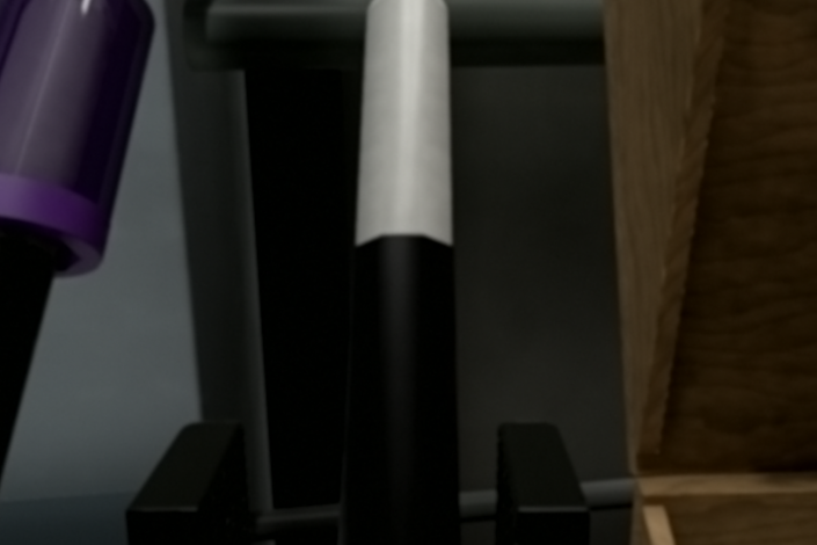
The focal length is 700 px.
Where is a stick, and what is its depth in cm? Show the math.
Location: (401, 248)
Endpoints: (346, 374), (457, 374)
Apparent size = 457 - 346 = 111 px
True size: about 1.6 cm
Distance from the camera = focal length * true size / apparent size = 700 * 1.6 / 111 = 10.1 cm
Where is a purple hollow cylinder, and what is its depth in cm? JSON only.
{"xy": [28, 172], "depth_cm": 11.1}
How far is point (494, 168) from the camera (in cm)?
54.6
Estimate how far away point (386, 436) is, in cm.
9.3
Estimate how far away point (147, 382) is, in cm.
38.5
